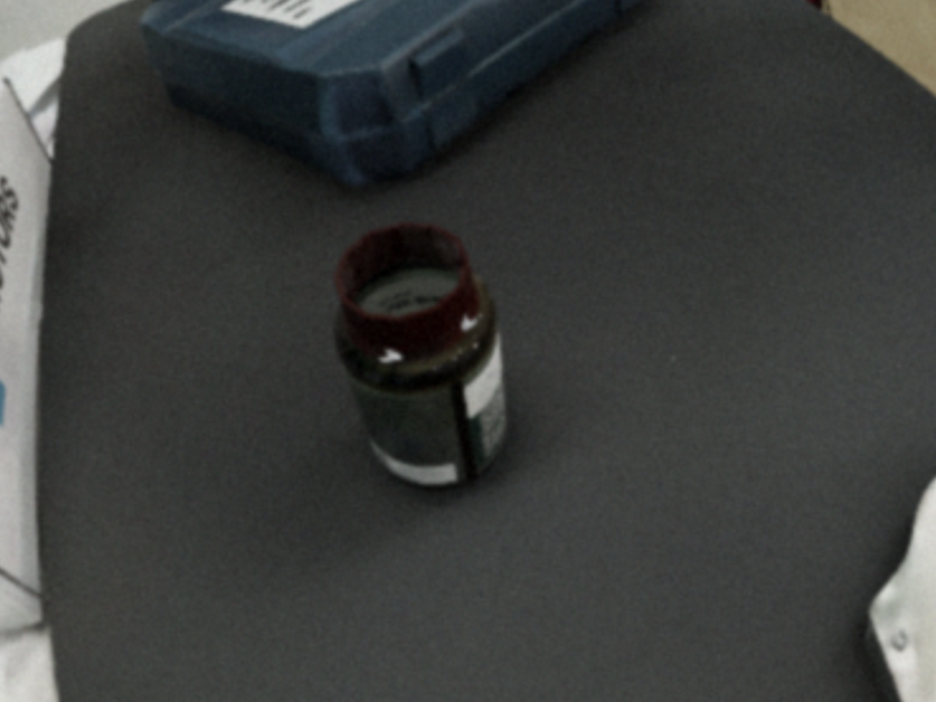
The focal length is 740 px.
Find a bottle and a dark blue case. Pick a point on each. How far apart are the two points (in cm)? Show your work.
Bottle: at (396, 361), depth ≈ 25.8 cm
Dark blue case: at (460, 29), depth ≈ 41.1 cm
Offset across the image ≈ 22.4 cm
Depth offset = 41.1 − 25.8 = 15.3 cm
Distance = √(offset across the image² + depth offset²) = √(22.4² + 15.3²) = 27.1 cm
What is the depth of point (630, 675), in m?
0.268
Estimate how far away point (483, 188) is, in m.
0.438
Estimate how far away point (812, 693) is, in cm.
24.4
